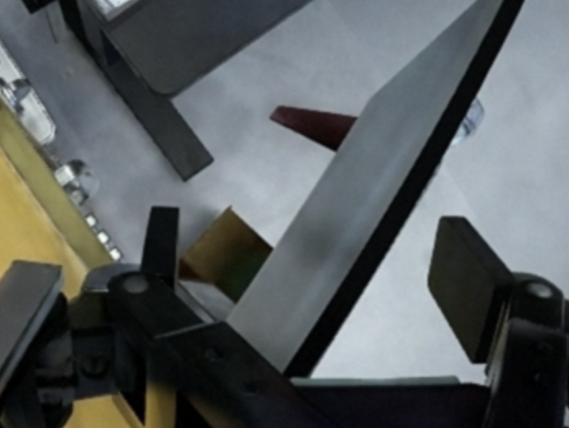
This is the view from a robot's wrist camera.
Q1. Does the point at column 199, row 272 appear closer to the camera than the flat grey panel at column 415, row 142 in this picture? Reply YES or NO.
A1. NO

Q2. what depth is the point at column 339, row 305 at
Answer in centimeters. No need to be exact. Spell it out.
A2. twenty-four centimetres

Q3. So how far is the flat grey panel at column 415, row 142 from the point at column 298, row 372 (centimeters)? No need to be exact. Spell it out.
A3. eleven centimetres

